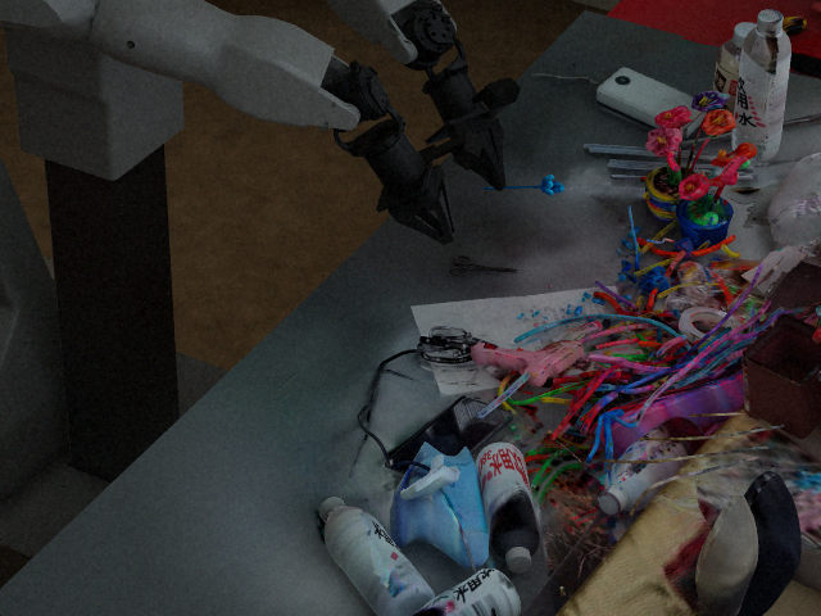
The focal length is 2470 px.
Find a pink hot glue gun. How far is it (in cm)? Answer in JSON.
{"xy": [552, 356], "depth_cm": 288.7}
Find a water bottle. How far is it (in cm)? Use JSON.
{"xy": [406, 587], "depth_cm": 252.1}
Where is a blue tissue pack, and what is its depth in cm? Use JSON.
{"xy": [427, 503], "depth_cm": 263.3}
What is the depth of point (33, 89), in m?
3.17
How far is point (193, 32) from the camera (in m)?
2.88
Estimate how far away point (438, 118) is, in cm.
485.9
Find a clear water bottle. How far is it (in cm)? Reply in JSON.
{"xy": [763, 117], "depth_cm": 321.2}
